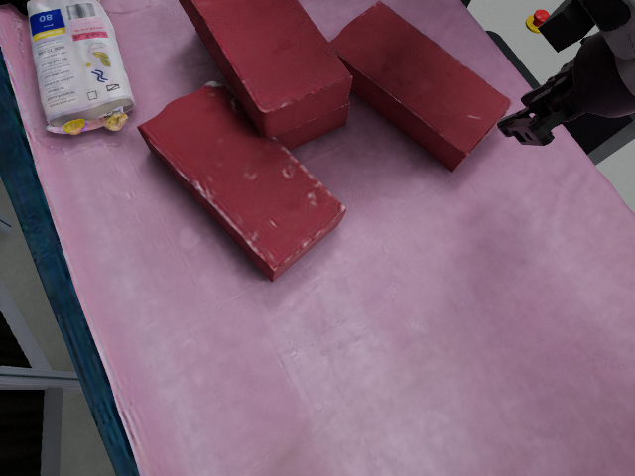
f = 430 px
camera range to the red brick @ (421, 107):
55.1 cm
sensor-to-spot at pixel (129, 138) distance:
55.1 cm
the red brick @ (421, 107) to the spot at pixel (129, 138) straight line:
37.9 cm
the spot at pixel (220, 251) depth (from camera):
51.4 cm
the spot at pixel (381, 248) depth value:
53.5 cm
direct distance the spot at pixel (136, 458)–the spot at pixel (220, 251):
23.3 cm
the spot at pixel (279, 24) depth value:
49.8 cm
